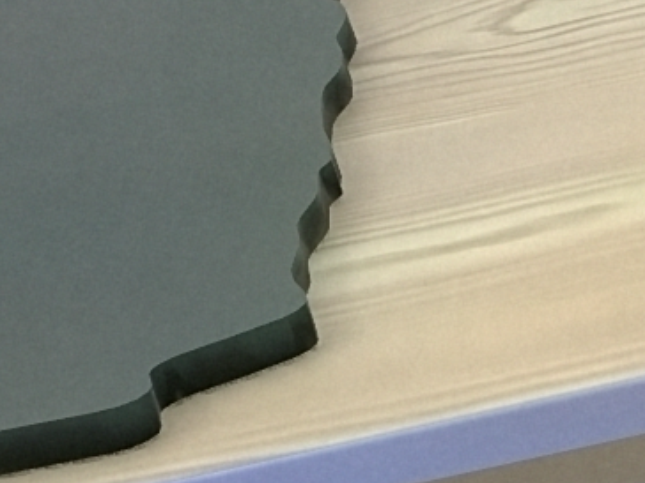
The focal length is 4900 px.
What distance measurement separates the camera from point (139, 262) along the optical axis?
4.519 ft

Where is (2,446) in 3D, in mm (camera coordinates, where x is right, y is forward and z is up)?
(-84, 1278, -54)

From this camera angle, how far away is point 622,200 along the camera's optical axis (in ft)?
4.488

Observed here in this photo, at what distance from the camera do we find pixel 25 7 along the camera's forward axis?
1.653 metres

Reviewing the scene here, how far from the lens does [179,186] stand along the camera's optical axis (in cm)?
143.3

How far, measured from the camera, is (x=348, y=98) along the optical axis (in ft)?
4.945

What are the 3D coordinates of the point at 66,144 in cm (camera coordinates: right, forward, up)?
(-7.8, 149.6, 3.0)

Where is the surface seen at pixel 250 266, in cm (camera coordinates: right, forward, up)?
(-2.0, 135.3, -0.7)

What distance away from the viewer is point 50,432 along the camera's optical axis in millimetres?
1276

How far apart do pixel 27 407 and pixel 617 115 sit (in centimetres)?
23.6

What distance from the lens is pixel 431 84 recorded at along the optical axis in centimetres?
150.8

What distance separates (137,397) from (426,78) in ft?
0.874

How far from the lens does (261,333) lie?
1.307 metres

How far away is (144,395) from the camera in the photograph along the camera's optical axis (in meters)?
1.278
